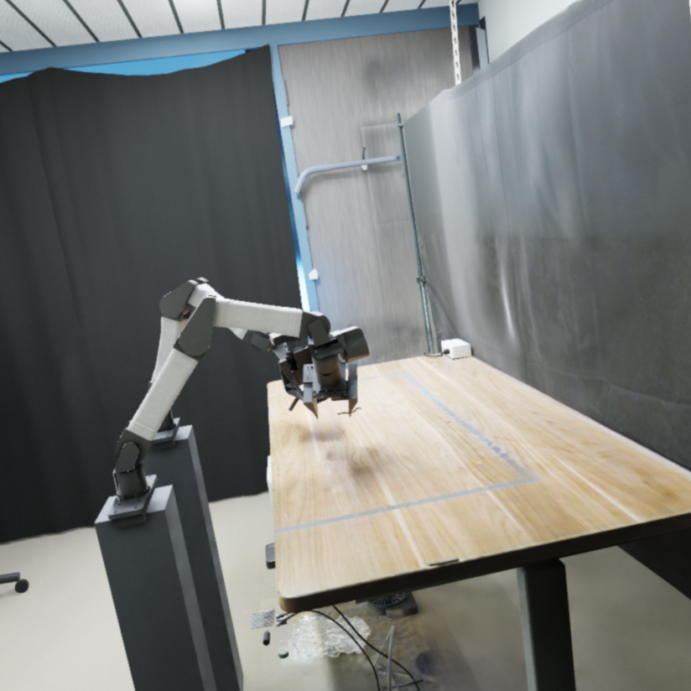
Work out how far the point at (436, 541) is from the camera's viewpoint.
Answer:
~1.01 meters
Depth of the point at (620, 625) from the viewer?
Answer:
~2.05 meters
How far from the camera would you say the point at (547, 585) is?
Answer:
~0.98 meters
Estimate how far from the lens the point at (556, 631) is.
Answer:
~1.00 meters
Let me know the depth of the point at (141, 439).
Answer:
~1.33 meters
Measure how far the point at (243, 323) and the point at (547, 585) are from each other.
Answer:
~0.76 meters
Identify the one closer to the camera: the point at (243, 323) or the point at (189, 453).
Answer:
the point at (243, 323)
